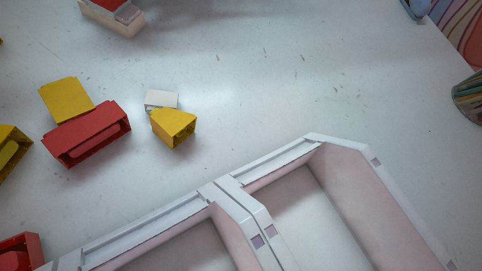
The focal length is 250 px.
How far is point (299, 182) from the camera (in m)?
0.271
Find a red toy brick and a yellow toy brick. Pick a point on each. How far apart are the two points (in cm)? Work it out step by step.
Red toy brick: pixel (79, 138), depth ≈ 20.8 cm
Yellow toy brick: pixel (171, 133), depth ≈ 22.8 cm
Difference in the image plane ≈ 7.0 cm
Depth difference = 22.8 - 20.8 = 2.0 cm
Straight-line distance = √(difference in the image plane² + depth difference²) = √(7.0² + 2.0²) = 7.3 cm
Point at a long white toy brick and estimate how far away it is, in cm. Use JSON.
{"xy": [130, 27], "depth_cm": 29.0}
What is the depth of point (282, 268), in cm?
15.9
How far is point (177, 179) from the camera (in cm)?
24.4
